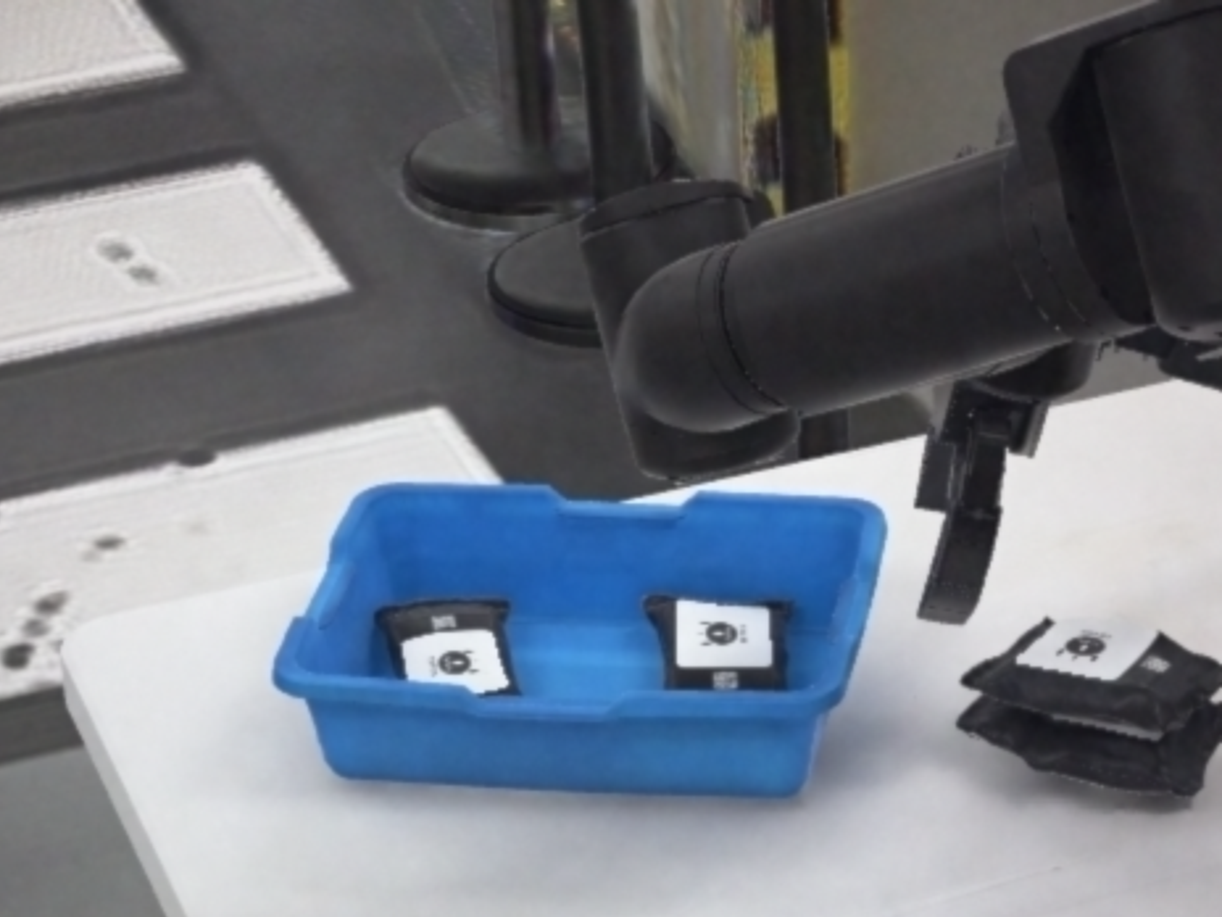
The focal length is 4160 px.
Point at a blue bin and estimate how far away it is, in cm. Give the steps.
Pixel: (612, 649)
Endpoints: (287, 630), (858, 648)
Span in the image = sqrt((858 - 287)**2 + (648 - 630)**2) = 571 px
Actual span ~ 32.1 cm
Depth = focal length * actual span / span in the image = 4160 * 32.1 / 571 = 233.9 cm
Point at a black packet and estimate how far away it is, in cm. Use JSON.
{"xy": [1075, 686], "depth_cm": 225.1}
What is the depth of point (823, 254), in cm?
172.3
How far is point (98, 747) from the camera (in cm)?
241.1
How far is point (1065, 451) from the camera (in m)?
2.63
